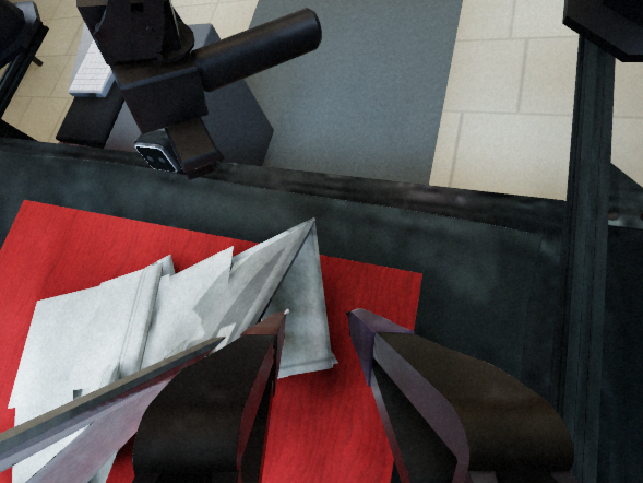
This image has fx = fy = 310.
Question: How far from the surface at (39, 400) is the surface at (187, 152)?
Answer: ~216 mm

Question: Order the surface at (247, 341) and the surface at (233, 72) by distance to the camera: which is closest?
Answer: The surface at (247, 341)

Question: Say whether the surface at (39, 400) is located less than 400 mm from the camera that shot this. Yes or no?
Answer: Yes

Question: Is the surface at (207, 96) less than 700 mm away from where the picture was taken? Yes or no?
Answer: No

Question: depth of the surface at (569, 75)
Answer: ~1110 mm

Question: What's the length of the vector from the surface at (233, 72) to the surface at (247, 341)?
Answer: ~188 mm

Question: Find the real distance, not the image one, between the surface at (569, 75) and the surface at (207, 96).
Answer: ~1176 mm

